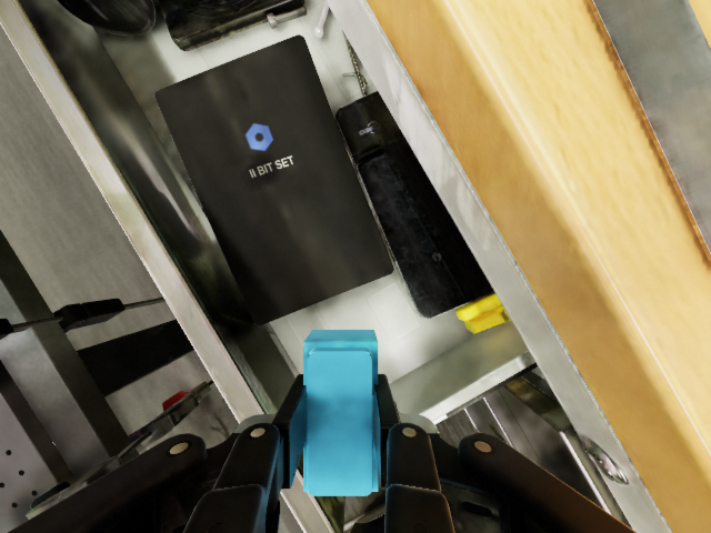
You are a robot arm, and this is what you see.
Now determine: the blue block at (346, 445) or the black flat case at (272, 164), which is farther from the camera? black flat case
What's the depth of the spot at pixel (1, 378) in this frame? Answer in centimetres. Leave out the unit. 25.7
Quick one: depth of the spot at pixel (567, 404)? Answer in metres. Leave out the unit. 0.139
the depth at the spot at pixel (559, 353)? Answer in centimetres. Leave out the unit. 11.8
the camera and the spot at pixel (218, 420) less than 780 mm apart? No.
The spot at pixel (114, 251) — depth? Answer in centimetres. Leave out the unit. 104.3
